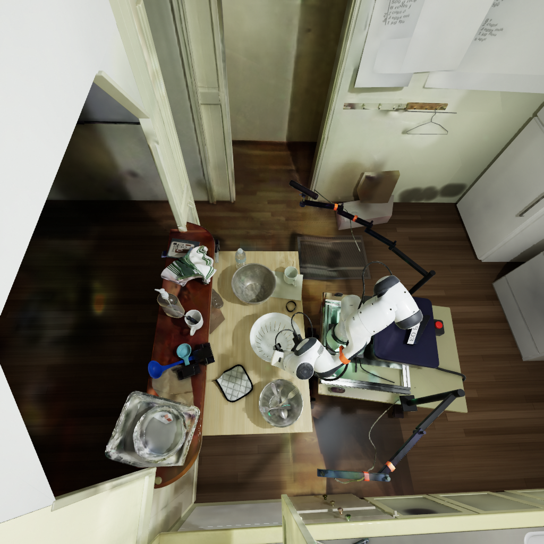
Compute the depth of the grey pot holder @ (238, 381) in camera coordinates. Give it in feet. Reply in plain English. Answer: The camera depth at the grey pot holder @ (238, 381) is 5.3 ft.
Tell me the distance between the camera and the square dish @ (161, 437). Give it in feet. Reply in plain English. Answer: In this image, the depth of the square dish @ (161, 437) is roughly 4.4 ft.
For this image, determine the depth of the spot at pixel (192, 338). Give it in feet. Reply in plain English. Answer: Looking through the camera, the spot at pixel (192, 338) is about 5.1 ft away.
